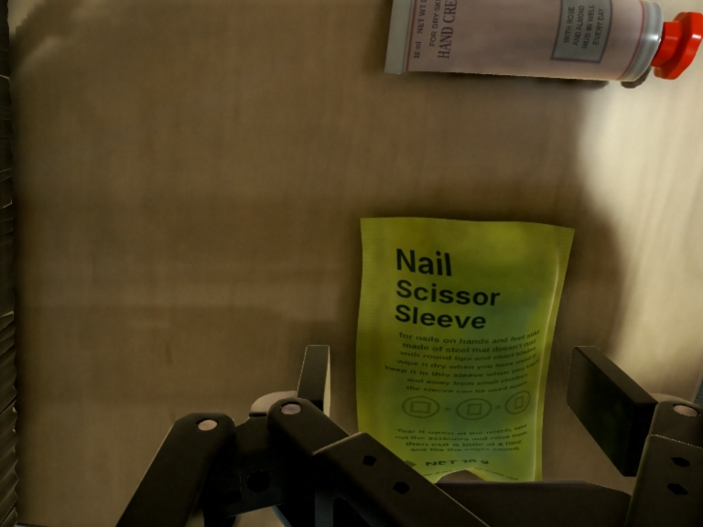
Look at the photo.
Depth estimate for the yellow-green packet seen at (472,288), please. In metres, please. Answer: approx. 0.143 metres
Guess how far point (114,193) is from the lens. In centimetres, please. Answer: approx. 15.4 centimetres
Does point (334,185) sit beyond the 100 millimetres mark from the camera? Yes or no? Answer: yes
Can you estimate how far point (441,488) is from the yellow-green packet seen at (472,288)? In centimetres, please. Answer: approx. 6.6 centimetres
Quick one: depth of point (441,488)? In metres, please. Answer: approx. 0.092 metres
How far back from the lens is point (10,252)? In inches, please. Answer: approx. 6.1 inches
